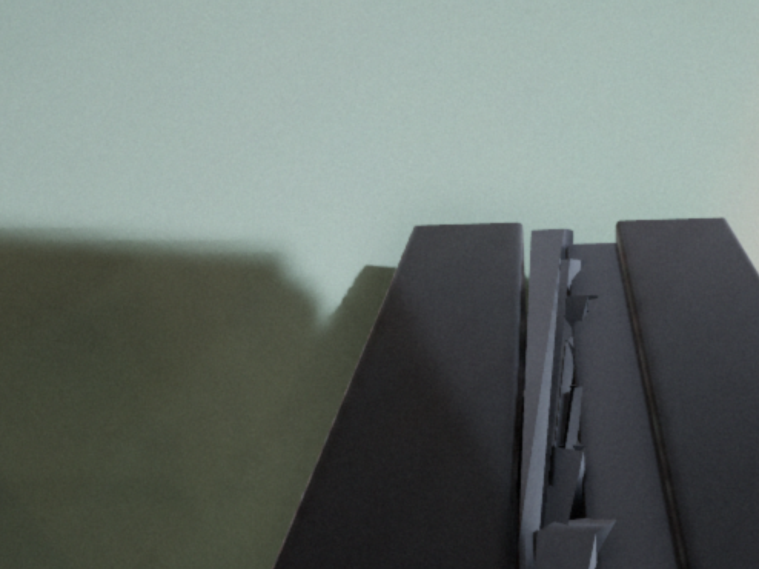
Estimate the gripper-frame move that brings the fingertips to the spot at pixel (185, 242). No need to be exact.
Left 1 inch, up 0 inches, forward 0 inches.

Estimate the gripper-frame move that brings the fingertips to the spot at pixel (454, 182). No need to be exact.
Left 0 inches, up 0 inches, forward 1 inch.

